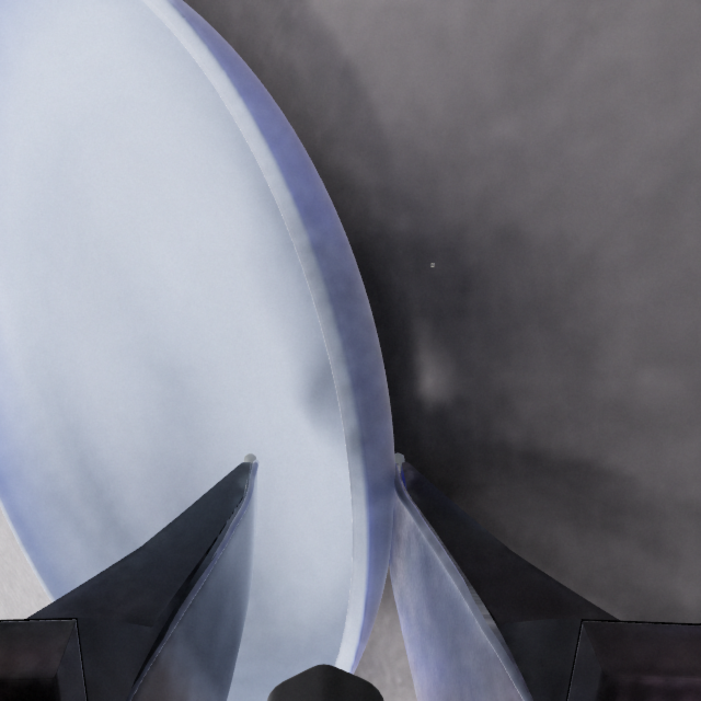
Is the distance from the camera to the point at column 323, row 356 greater than the distance to the point at column 218, row 527?
A: No B: Yes
B
I'd like to know the distance between the point at column 687, row 78 and the point at column 1, row 195.
A: 20.4 cm B: 32.5 cm
A
The point at column 641, row 124 is it farther from camera than the point at column 249, row 277?
A: No B: Yes
A
